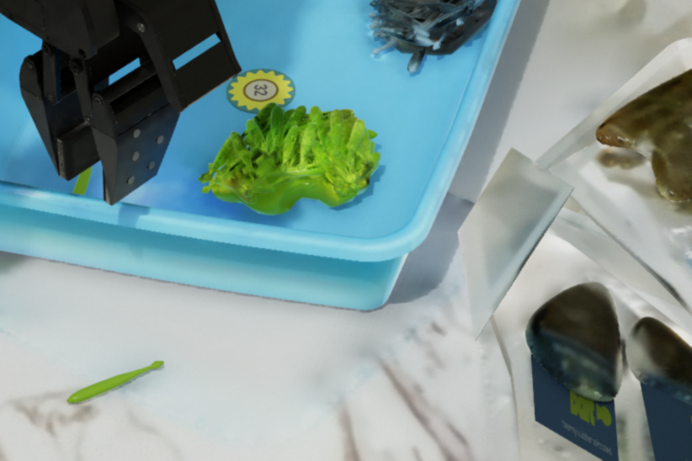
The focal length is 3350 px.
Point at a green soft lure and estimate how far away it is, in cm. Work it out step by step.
Position in the image: (92, 389)
Edge pixels: (66, 401), (163, 362)
Span in the image = √((163 − 66)² + (401 − 362)²) = 105 px
True span ≈ 4.6 cm
Distance from the camera = focal length × true span / span in the image = 3350 × 4.6 / 105 = 146.8 cm
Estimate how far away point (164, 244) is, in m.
1.45
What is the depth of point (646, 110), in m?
1.47
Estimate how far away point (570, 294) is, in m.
1.43
